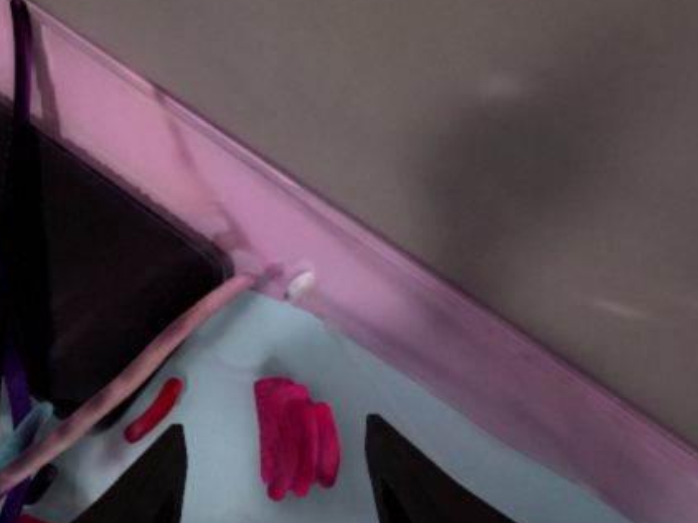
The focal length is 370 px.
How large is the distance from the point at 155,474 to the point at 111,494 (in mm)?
10

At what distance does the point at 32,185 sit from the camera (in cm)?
13.3

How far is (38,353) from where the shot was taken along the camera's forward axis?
0.12 meters

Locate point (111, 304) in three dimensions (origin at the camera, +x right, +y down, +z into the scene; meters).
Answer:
(-0.098, 0.018, 0.132)

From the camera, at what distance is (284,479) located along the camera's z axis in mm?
130

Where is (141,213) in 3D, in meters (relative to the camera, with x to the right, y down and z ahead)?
(-0.090, -0.020, 0.141)

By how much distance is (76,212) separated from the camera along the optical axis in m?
0.14

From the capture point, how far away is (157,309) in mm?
136

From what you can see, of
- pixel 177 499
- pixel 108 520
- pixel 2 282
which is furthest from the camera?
pixel 2 282

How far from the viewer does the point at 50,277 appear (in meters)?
0.13

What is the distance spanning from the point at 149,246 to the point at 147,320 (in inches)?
1.20

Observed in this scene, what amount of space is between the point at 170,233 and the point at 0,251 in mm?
62

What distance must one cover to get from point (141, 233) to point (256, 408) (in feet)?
0.28

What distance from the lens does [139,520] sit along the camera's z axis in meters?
0.06

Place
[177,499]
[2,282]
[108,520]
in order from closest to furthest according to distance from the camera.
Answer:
[108,520]
[177,499]
[2,282]

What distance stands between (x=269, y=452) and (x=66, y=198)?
133 mm

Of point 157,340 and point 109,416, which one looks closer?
point 157,340

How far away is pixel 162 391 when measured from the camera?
0.435ft

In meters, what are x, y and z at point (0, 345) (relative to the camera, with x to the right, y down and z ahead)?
(-0.122, 0.030, 0.107)

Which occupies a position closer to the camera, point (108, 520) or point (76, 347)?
point (108, 520)

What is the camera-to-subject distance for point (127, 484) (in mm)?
64

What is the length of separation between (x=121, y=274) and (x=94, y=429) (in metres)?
0.06

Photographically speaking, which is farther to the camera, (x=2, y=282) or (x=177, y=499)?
(x=2, y=282)
